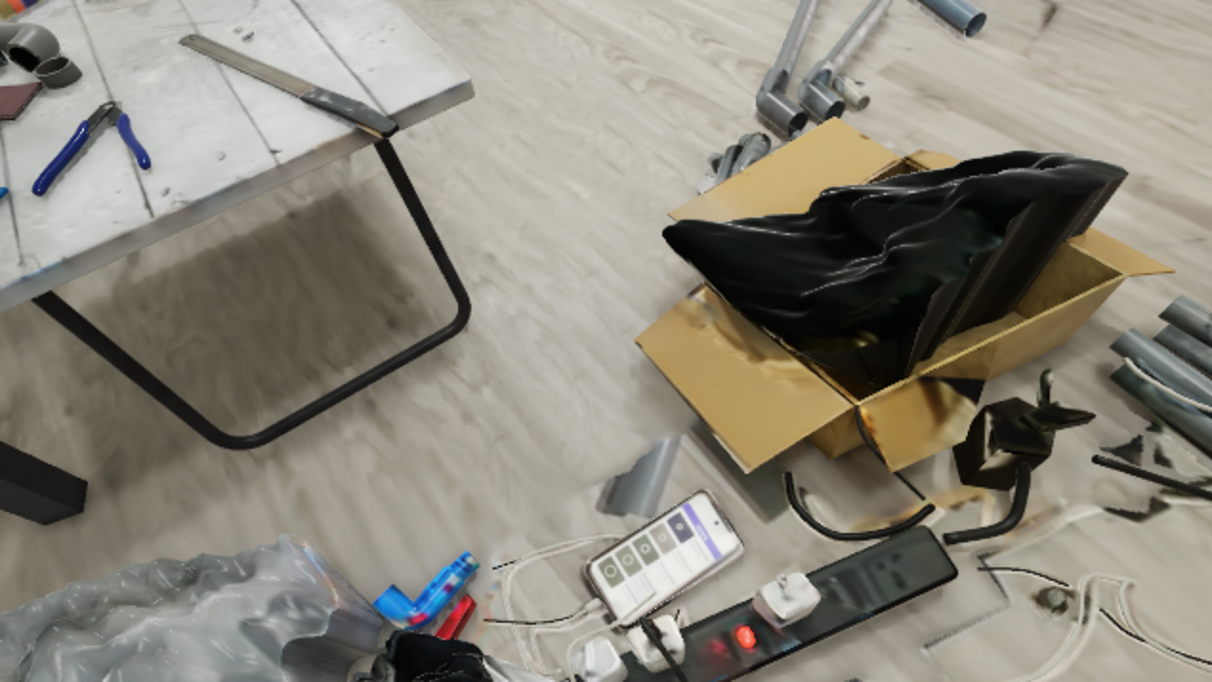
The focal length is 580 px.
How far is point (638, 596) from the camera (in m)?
0.559
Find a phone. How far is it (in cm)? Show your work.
Position in the image: (649, 558)
Opposite edges: (601, 598), (727, 519)
Apparent size = sqrt((727 - 601)**2 + (598 - 519)**2) = 149 px
Physical size ~ 14.9 cm
Depth = focal length * physical size / apparent size = 580 * 14.9 / 149 = 58.0 cm
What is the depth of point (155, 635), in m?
0.437
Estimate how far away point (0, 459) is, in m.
0.592
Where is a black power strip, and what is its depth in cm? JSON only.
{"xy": [695, 648], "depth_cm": 50.4}
